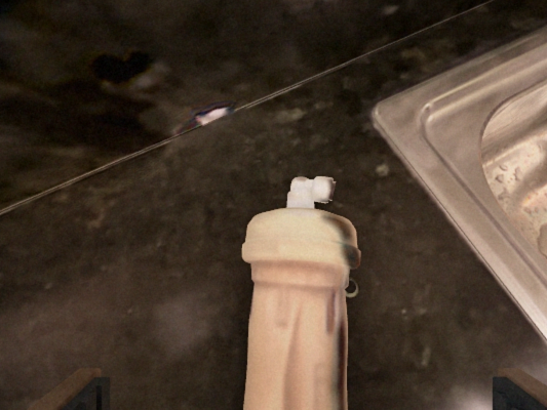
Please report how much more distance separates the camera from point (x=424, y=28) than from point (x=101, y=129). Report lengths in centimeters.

7.4 centimetres

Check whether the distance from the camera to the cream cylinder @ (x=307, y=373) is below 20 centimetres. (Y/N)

Y

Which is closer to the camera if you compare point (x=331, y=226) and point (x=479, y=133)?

point (x=331, y=226)

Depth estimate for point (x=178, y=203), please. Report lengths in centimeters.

18.9 centimetres

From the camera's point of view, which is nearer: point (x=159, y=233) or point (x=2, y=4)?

point (x=2, y=4)

